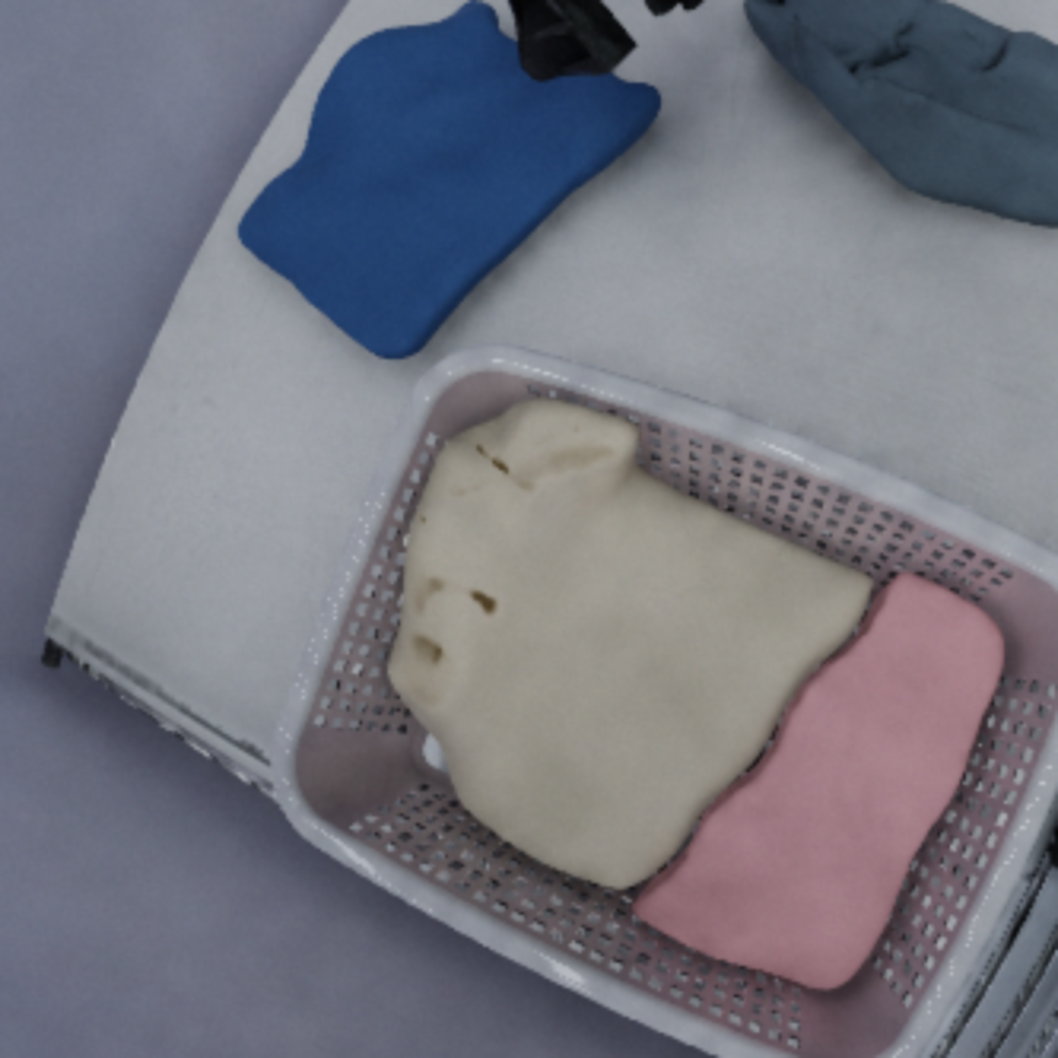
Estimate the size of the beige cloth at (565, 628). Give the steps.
Actual size ≈ 21.2 cm
Endpoints: (410, 527), (758, 754)
Size in the image = sqrt((758 - 410)^2 + (754 - 527)^2) = 415 px
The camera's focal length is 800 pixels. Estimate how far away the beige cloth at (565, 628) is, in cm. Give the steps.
Distance from the camera = focal length * actual size / size in the image = 800 * 21.2 / 415 = 40.9 cm
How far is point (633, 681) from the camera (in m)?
0.40
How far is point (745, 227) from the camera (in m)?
0.44
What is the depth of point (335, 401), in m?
0.52
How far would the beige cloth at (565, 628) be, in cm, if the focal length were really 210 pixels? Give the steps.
Distance from the camera = focal length * actual size / size in the image = 210 * 21.2 / 415 = 10.7 cm
